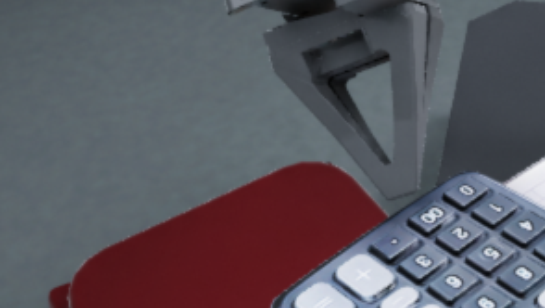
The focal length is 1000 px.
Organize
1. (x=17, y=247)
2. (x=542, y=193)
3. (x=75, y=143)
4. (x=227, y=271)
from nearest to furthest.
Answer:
1. (x=542, y=193)
2. (x=227, y=271)
3. (x=17, y=247)
4. (x=75, y=143)

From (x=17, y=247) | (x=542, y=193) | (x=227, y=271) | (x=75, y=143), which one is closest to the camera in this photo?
(x=542, y=193)

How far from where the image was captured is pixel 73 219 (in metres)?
1.536

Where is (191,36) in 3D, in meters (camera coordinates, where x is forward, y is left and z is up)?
(1.847, 0.147, 0.215)

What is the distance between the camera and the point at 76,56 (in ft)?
6.003

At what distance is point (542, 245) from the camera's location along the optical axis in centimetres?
39.6

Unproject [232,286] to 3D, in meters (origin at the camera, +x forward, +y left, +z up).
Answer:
(0.828, 0.033, -0.110)

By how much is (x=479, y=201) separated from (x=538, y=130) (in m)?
0.846

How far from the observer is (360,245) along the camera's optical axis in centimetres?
41.8

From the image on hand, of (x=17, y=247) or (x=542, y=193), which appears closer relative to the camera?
(x=542, y=193)

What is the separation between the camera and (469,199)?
425mm

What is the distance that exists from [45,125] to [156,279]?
91.8 cm

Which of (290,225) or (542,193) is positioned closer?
(542,193)

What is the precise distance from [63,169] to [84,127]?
102 mm

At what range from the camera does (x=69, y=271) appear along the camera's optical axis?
1461 millimetres

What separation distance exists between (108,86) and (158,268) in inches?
37.63

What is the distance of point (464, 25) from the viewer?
180.7cm

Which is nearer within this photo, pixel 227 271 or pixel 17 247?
pixel 227 271

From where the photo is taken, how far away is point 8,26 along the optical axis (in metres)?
1.912

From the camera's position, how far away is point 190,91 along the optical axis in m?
1.733

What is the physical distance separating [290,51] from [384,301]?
0.112 meters

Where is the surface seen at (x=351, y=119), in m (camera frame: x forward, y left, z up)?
(0.427, -0.034, 0.015)
